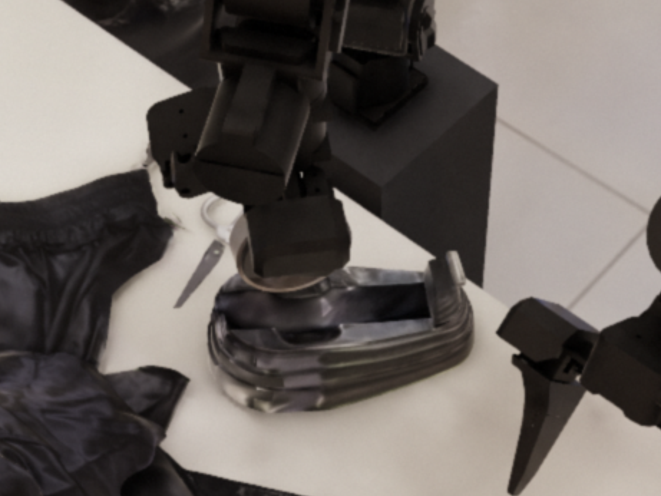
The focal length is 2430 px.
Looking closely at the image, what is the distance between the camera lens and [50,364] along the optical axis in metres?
1.713

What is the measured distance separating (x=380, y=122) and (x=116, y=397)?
0.331 meters

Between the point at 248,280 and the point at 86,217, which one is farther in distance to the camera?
the point at 86,217

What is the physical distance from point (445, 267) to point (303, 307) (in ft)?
0.347

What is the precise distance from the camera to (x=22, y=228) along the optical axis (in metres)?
1.812

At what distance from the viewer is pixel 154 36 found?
252.9 centimetres

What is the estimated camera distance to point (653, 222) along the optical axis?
1.235m

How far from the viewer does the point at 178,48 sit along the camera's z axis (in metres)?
2.584

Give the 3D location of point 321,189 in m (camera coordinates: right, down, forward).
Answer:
(-0.005, -0.037, 1.549)

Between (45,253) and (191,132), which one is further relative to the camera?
(45,253)

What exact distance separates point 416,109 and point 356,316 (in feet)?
0.720

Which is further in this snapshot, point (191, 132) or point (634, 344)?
point (191, 132)

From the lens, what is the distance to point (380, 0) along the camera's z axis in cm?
176.7

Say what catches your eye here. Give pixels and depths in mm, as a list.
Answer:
- white handled scissors [201,268]: 1805 mm
- black tape dispenser [343,320]: 1759 mm

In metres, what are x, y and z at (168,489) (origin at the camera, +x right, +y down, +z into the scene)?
(-0.111, 0.165, 1.658)

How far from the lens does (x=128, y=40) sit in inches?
98.08

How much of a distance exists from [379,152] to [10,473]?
0.458m

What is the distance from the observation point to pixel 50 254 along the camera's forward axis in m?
1.805
